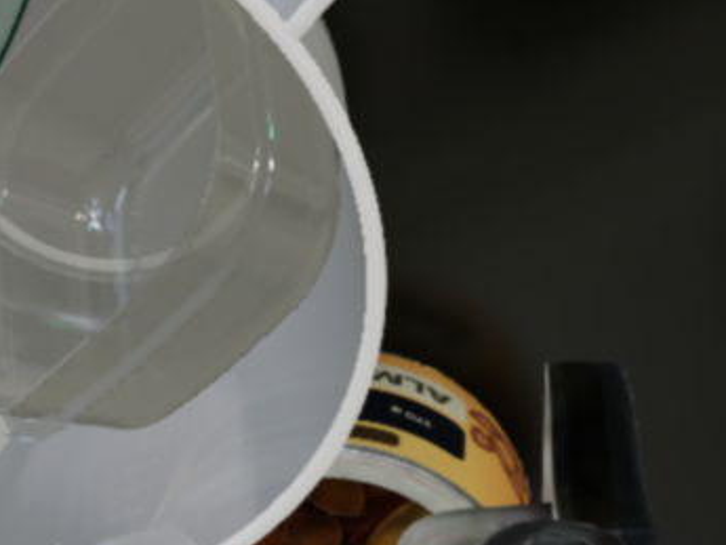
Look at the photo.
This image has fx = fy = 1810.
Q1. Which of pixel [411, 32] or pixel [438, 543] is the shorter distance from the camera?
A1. pixel [438, 543]

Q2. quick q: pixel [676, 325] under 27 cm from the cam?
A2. No

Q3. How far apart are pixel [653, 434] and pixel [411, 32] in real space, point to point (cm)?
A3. 10.7

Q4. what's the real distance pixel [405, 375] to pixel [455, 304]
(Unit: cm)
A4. 2.1

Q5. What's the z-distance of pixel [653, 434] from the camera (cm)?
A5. 41.0

